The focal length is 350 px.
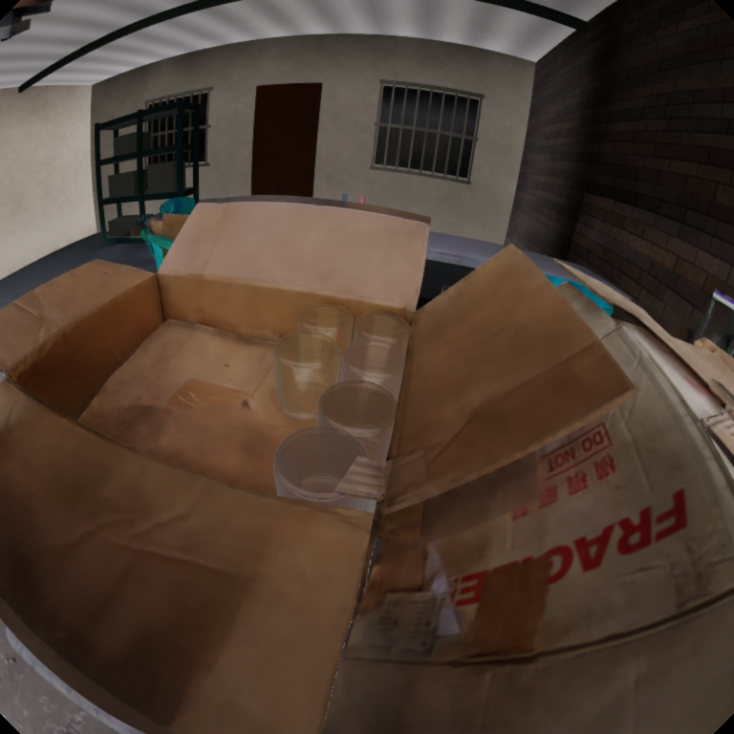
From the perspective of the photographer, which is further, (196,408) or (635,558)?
(196,408)

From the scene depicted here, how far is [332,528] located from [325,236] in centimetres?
35.2

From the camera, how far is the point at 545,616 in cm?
15.0

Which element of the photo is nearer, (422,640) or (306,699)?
(306,699)

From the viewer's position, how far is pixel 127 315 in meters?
0.369

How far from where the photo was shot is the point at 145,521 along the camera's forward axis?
0.468 feet

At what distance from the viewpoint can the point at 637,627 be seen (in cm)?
10.1

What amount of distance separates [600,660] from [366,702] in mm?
174

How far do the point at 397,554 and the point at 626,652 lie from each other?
0.232 metres

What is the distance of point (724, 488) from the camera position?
109 millimetres

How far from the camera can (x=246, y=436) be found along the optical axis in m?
0.299

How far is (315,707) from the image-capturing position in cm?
8.3

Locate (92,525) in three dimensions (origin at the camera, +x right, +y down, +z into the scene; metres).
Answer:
(-0.147, 0.084, 0.131)

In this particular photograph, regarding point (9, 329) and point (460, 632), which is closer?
point (460, 632)

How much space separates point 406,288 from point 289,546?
12.20 inches

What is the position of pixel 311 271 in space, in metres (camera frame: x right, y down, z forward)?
(-0.066, -0.112, 0.396)

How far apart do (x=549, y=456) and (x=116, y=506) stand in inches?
11.67

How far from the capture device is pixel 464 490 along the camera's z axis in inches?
11.73

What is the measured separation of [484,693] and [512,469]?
0.179 meters

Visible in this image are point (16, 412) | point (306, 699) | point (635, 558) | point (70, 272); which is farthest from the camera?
point (70, 272)

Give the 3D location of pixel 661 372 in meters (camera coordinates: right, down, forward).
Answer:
(0.228, 0.004, 0.201)

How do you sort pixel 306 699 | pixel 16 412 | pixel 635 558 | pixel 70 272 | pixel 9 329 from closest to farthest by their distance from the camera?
pixel 306 699 → pixel 635 558 → pixel 16 412 → pixel 9 329 → pixel 70 272

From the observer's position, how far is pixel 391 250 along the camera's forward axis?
405 millimetres
